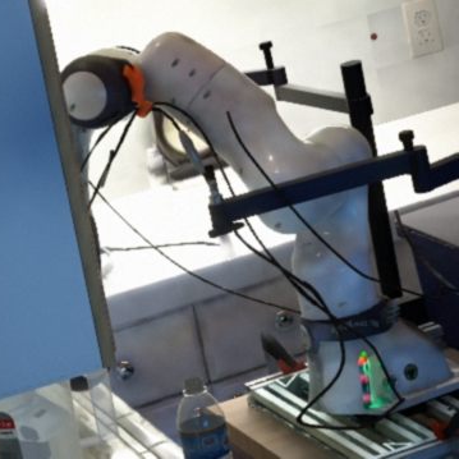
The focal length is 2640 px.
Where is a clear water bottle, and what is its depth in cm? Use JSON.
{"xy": [203, 444], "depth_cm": 338.1}
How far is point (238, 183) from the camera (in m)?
5.054
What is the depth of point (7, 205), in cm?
255.7
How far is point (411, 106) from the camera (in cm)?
528.0
